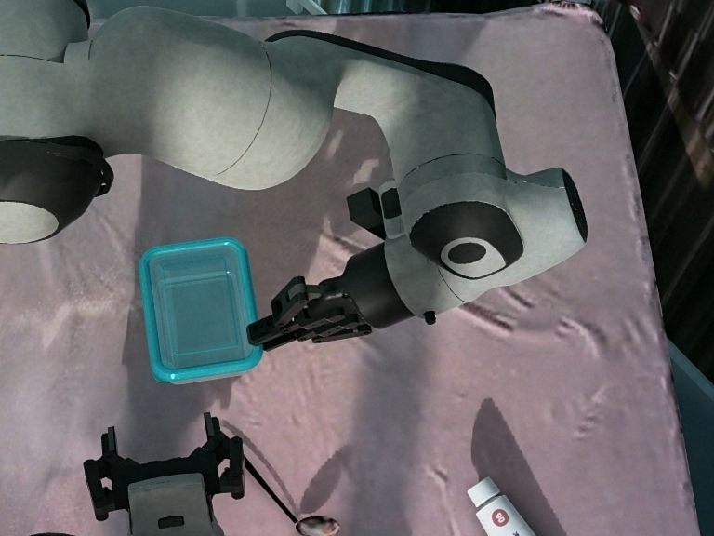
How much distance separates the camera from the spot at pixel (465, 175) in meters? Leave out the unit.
1.22
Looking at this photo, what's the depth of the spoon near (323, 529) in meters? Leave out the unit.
1.41
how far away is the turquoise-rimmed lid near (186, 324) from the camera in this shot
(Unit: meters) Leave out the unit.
1.44
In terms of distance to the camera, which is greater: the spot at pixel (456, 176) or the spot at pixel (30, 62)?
spot at pixel (456, 176)
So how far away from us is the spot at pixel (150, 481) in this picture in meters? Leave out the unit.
1.23
